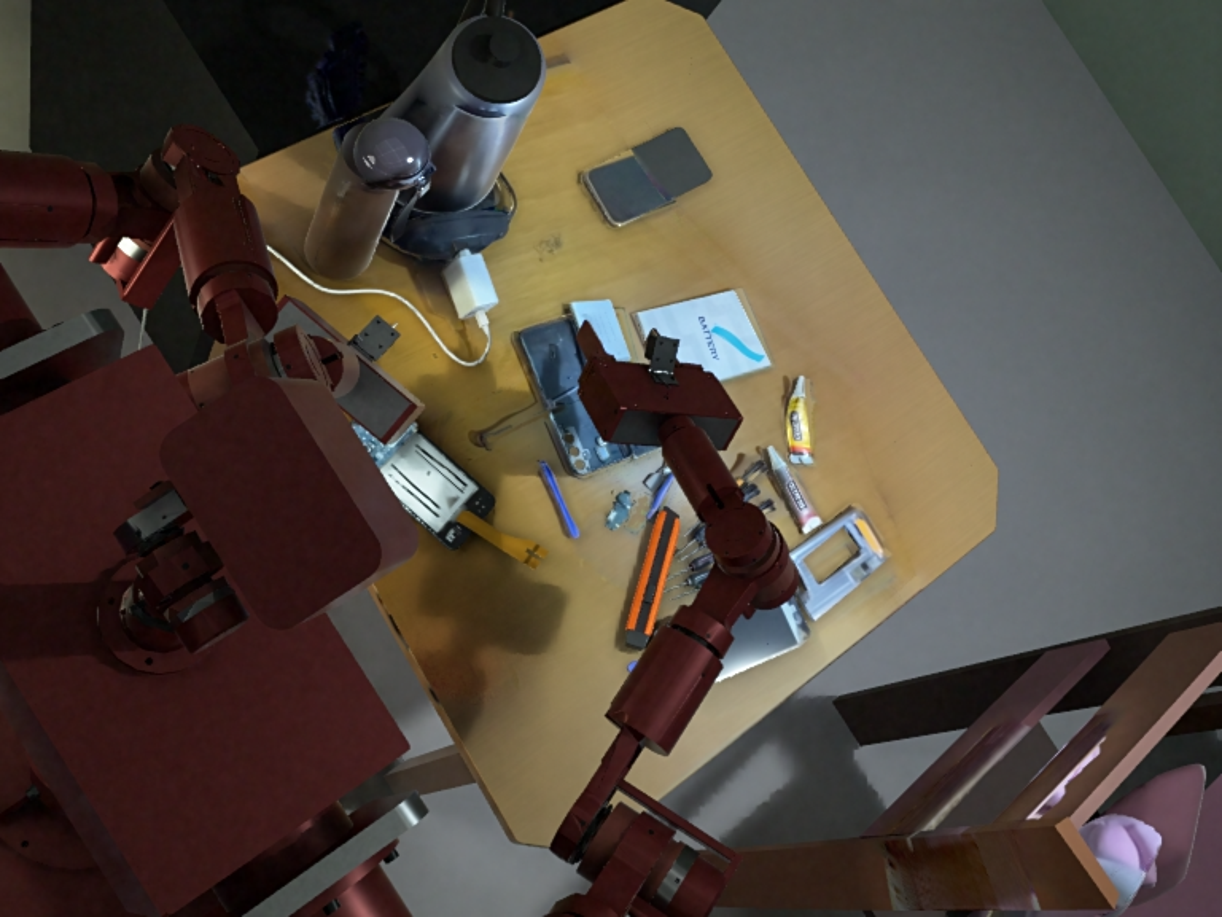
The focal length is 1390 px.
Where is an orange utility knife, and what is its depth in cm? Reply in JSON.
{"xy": [662, 550], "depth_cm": 148.2}
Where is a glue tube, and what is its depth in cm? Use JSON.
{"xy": [799, 511], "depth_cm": 156.7}
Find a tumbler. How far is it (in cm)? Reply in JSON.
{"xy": [347, 239], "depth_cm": 136.1}
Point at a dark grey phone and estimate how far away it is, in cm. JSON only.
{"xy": [665, 169], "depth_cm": 162.7}
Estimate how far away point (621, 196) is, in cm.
159.4
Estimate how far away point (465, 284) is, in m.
1.449
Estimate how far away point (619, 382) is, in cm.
130.9
